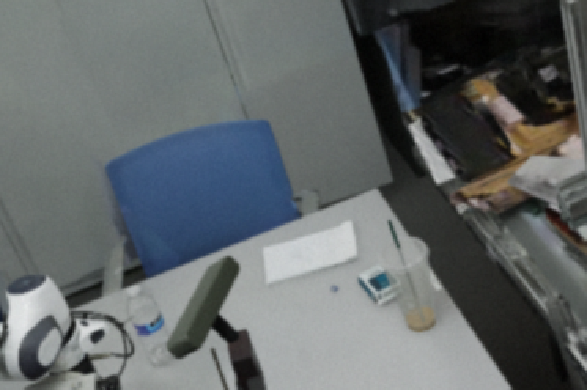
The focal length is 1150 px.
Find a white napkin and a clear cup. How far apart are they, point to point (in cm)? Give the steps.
White napkin: pixel (343, 252), depth ~ 258.0 cm
Clear cup: pixel (406, 286), depth ~ 223.2 cm
Difference across the image ~ 11.4 cm
Depth difference = 258.0 - 223.2 = 34.8 cm
Distance = sqrt(difference across the image**2 + depth difference**2) = sqrt(11.4**2 + 34.8**2) = 36.6 cm
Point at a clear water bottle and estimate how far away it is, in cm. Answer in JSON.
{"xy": [148, 309], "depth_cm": 235.1}
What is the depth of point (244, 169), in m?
2.919
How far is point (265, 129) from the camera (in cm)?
287.6
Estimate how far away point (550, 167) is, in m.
2.482
